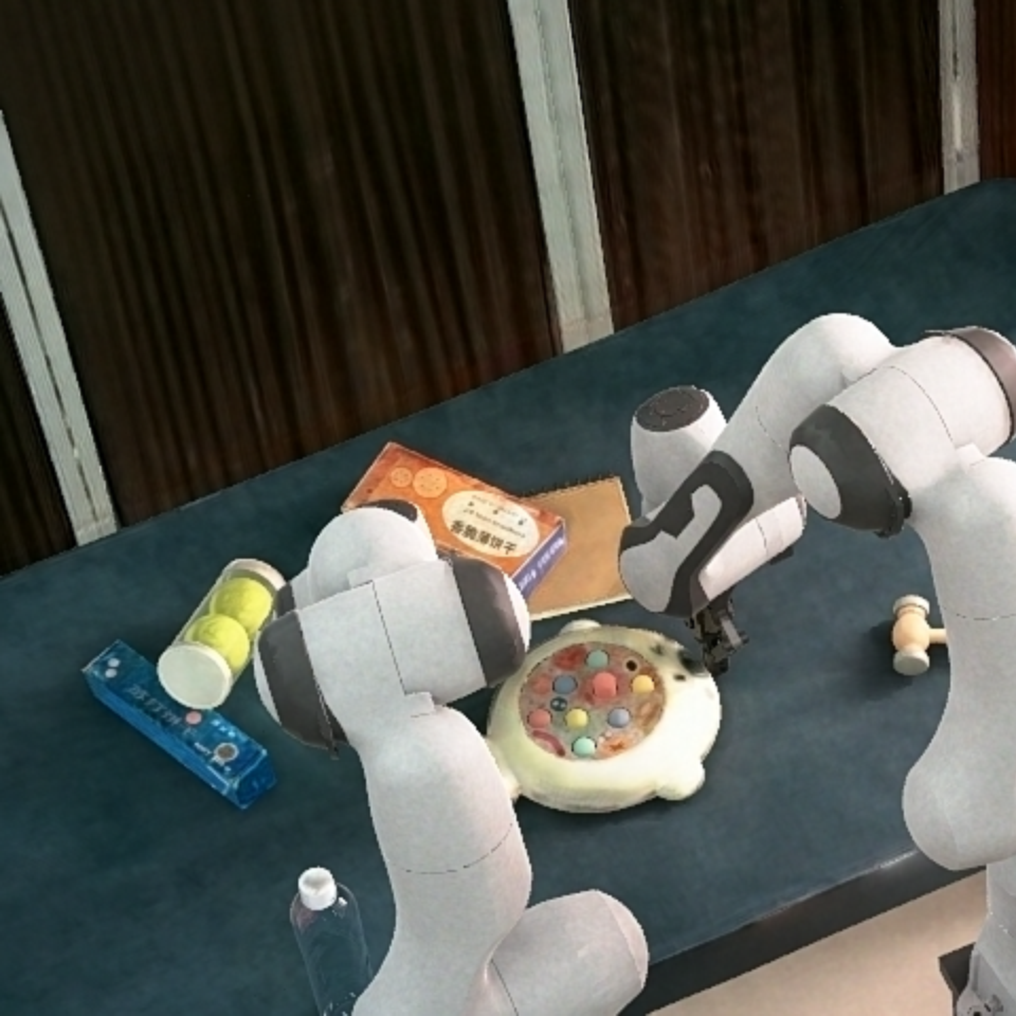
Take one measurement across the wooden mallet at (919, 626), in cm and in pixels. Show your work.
True size ≈ 7.6 cm
Opposite edges: (919, 596), (919, 672)
Size in pixels = 672 − 596 = 76 px
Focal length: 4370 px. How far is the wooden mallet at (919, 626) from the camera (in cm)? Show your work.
Distance = focal length × true size ÷ size in pixels = 4370 × 7.6 ÷ 76 = 437.0 cm
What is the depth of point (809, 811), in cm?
409.6
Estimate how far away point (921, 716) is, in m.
4.151
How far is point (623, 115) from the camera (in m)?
4.739
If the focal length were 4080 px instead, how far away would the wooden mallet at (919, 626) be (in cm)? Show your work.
Distance = focal length × true size ÷ size in pixels = 4080 × 7.6 ÷ 76 = 408.0 cm
